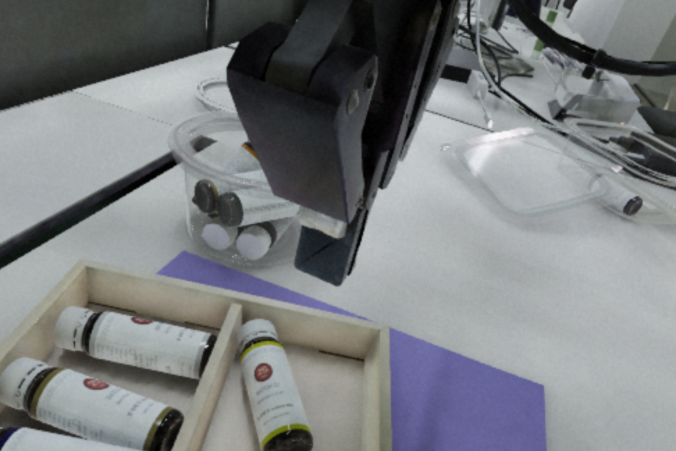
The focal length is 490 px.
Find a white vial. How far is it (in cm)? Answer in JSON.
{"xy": [160, 340], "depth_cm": 24.7}
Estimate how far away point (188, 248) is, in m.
0.355
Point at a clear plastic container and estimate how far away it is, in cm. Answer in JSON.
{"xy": [545, 164], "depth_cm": 57.0}
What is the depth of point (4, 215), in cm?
33.9
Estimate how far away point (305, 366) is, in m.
0.285
